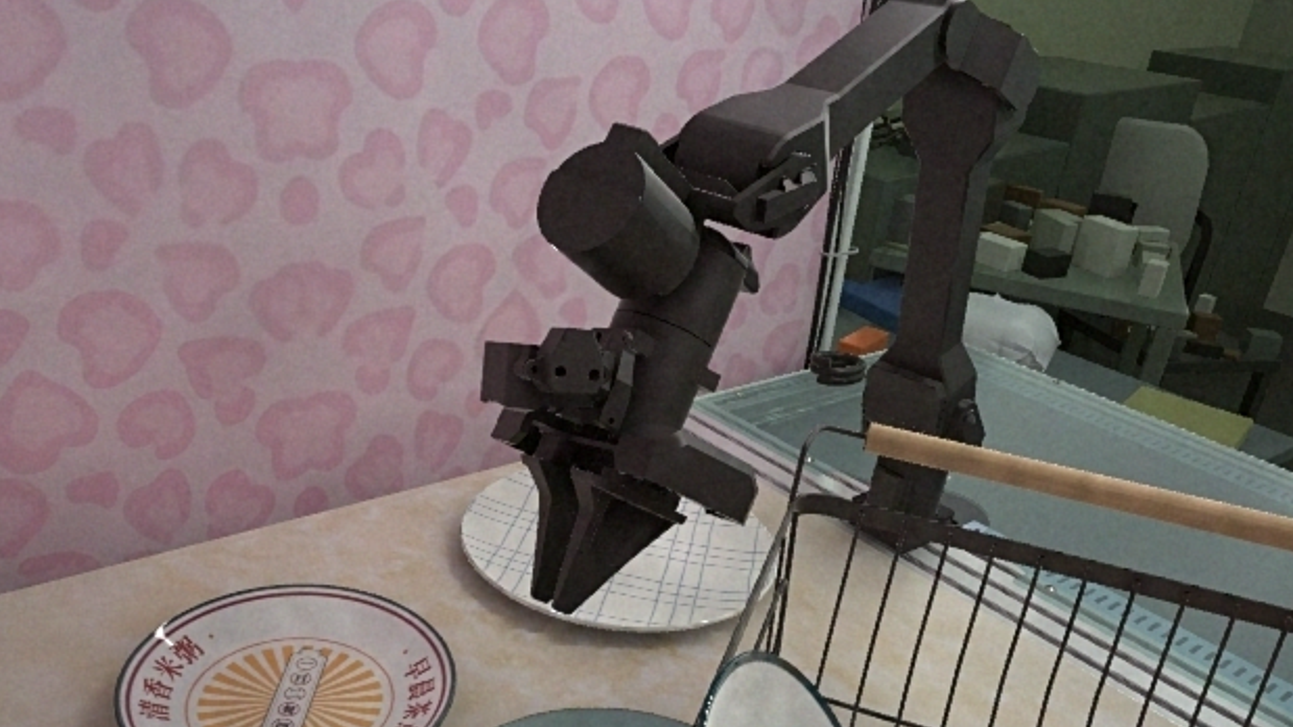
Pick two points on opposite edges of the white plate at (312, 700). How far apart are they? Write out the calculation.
Physical span ≈ 19.8 cm
Edges: (113, 709), (455, 671)
Apparent span = √((455 - 113)² + (709 - 671)²) = 344 px
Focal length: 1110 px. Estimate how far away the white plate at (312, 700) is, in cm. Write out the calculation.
Depth = focal length · physical span / apparent span = 1110 · 19.8 / 344 = 63.9 cm
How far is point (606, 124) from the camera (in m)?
1.01
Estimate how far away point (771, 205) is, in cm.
54.8
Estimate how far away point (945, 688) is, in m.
0.77
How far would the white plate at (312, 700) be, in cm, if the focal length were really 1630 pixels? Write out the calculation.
Depth = focal length · physical span / apparent span = 1630 · 19.8 / 344 = 93.8 cm
